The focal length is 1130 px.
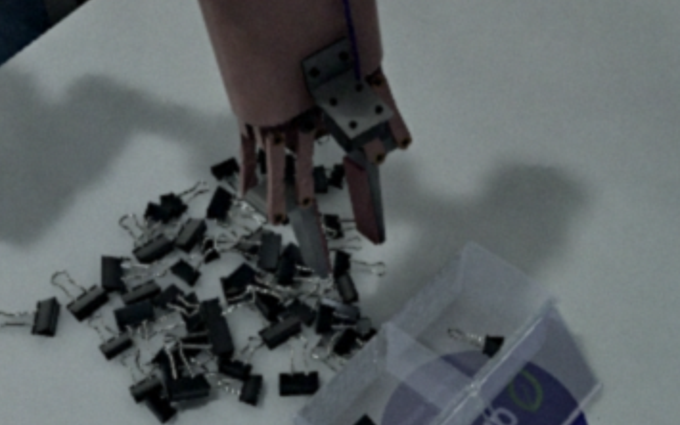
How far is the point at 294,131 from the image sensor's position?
0.586m

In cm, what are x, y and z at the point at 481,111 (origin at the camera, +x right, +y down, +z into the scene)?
(10.5, -7.4, 85.1)

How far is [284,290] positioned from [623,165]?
0.266 metres

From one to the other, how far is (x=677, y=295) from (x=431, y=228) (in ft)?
0.549

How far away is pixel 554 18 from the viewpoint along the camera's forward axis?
91.6 centimetres

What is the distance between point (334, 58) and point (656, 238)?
0.318 m

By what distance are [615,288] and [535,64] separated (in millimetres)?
215

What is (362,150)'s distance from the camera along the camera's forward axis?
0.626m

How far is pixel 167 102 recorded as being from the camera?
0.861 meters

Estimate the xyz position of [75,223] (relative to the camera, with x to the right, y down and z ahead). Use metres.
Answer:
(-0.185, 0.007, 0.787)

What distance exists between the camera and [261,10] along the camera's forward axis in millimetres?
525

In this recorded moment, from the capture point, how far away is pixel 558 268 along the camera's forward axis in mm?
758

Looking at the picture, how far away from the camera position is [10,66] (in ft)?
2.913

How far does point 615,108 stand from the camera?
0.852 meters

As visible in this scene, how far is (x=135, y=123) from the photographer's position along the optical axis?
0.847 metres

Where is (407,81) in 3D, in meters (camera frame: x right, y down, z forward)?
(0.051, -0.100, 0.873)
